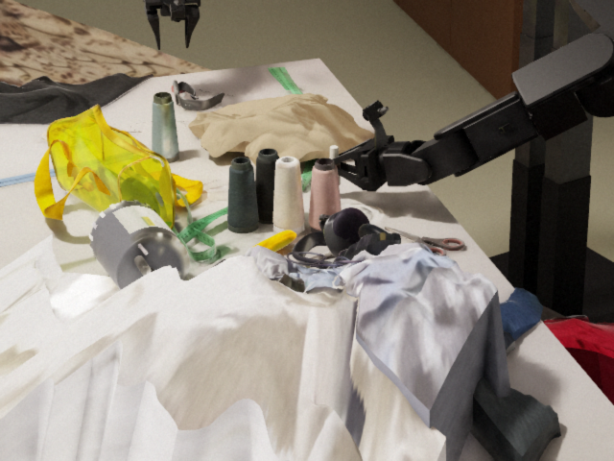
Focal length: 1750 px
Input: Would you say point (404,364) or the dark grey wristwatch @ (204,105) is farther from the camera?
a) point (404,364)
b) the dark grey wristwatch @ (204,105)
Output: b) the dark grey wristwatch @ (204,105)
Input: Check whether the distance from the camera to point (368,159) exceeds 700 centimetres.
a) Yes
b) No
Output: b) No
Input: How far is the pale blue patterned garment @ (412,330) from me, looking through this camera?
a) 813 centimetres
b) 223 centimetres
c) 1550 centimetres
d) 426 centimetres
Output: b) 223 centimetres
Input: Need depth of point (46,354) from the camera.
a) 110 centimetres
b) 232 centimetres
Output: b) 232 centimetres
Input: Pick the nearer of the clear yellow bag @ (98,150) and the dark blue-grey garment @ (515,416).
a) the dark blue-grey garment
b) the clear yellow bag
Output: a) the dark blue-grey garment
Input: Would point (483,144) be farther from the viewpoint than point (64,439)?
a) Yes
b) No
Output: a) Yes
